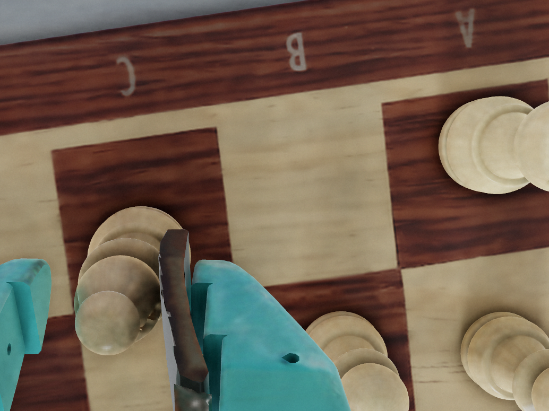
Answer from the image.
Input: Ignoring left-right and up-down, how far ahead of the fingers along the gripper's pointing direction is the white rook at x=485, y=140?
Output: 25 millimeters
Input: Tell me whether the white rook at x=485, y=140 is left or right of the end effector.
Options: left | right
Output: right
